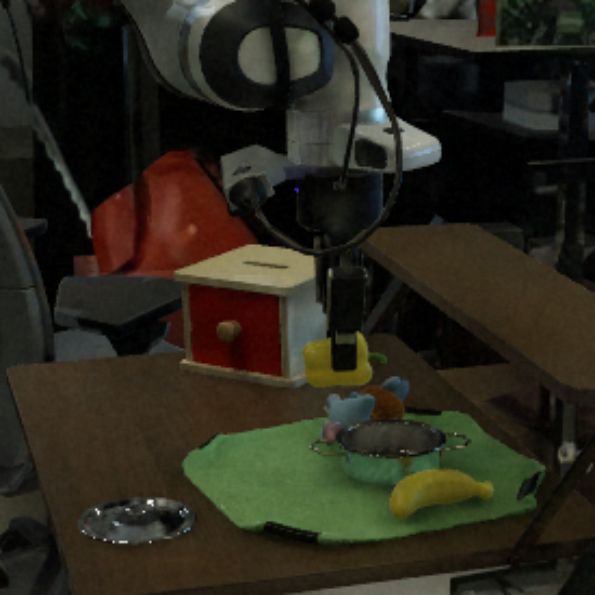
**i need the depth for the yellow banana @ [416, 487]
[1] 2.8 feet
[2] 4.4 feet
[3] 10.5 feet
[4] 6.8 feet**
[2] 4.4 feet

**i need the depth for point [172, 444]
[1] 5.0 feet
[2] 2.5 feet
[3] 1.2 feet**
[1] 5.0 feet

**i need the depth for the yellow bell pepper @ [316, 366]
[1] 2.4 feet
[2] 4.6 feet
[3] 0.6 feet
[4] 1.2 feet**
[2] 4.6 feet

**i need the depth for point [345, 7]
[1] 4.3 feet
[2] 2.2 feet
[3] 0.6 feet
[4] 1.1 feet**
[1] 4.3 feet

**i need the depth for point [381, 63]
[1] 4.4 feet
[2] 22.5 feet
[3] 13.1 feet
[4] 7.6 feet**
[1] 4.4 feet

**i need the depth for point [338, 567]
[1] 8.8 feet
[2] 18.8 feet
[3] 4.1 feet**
[3] 4.1 feet

